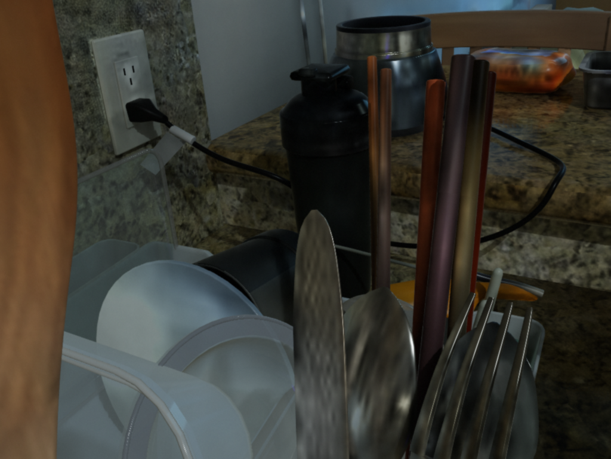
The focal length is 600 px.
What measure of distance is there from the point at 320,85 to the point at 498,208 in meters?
0.21

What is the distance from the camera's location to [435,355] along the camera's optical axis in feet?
0.74

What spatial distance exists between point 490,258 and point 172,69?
401 mm

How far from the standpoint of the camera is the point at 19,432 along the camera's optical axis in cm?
7.2

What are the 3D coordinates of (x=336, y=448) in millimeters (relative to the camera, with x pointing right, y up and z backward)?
(10, -67, -182)

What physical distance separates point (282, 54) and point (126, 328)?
0.61 meters

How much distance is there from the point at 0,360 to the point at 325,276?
12.4 centimetres

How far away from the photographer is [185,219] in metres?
0.71

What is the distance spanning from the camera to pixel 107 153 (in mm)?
592

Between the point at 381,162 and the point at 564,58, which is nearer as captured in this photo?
the point at 381,162

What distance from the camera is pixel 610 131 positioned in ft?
2.20

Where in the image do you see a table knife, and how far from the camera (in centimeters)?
[314,317], 18.8 centimeters

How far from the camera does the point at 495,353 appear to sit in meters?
0.16

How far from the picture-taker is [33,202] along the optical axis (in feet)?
0.23

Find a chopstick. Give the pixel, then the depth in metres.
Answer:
(468, 230), 0.222 metres

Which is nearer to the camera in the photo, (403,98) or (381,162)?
(381,162)

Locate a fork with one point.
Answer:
[458, 401]

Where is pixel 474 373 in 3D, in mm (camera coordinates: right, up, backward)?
(59, -50, -208)

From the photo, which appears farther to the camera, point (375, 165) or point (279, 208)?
point (279, 208)

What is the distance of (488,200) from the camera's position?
0.58m
